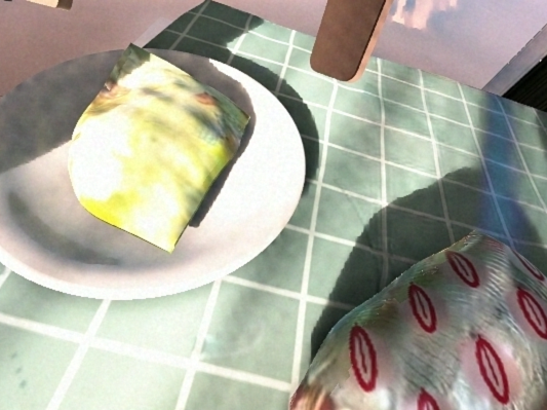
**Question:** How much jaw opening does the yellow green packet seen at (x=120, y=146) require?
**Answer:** 8 cm

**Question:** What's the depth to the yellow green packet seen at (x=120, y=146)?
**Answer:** 13 cm

